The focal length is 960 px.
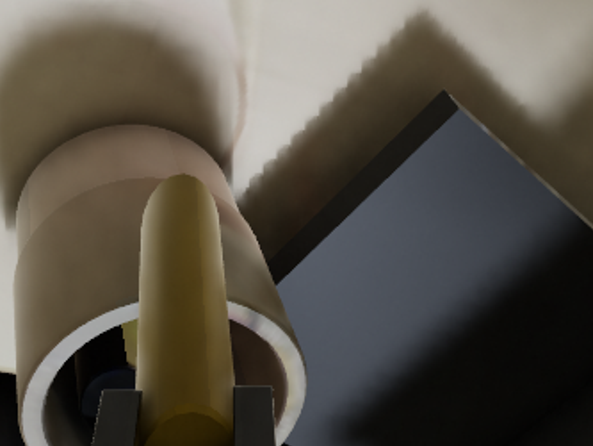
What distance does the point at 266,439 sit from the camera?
148 mm

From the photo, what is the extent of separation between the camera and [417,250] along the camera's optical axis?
370 millimetres

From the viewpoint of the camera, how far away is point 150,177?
0.324 metres

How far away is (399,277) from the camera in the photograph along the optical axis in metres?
0.376

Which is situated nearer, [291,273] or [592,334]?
[291,273]

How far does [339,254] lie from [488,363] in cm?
9.8

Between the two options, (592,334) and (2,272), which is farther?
(592,334)

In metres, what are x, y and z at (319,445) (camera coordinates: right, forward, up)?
(0.010, 0.421, -0.098)

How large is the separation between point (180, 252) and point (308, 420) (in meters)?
0.240

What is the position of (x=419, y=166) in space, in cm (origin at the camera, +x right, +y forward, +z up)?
(4.3, 34.8, 2.0)

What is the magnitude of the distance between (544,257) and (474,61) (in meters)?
0.081

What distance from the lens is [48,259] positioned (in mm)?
302

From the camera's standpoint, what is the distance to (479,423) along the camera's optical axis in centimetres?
43.8

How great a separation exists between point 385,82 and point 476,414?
15.7 cm

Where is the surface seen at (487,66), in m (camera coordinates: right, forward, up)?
(0.074, 0.386, 0.060)

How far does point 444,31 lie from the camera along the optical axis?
1.222ft

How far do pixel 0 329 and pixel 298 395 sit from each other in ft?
0.514

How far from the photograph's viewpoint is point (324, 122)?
0.382 m

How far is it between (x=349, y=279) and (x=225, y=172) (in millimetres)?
65

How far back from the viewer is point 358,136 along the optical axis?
0.390 meters
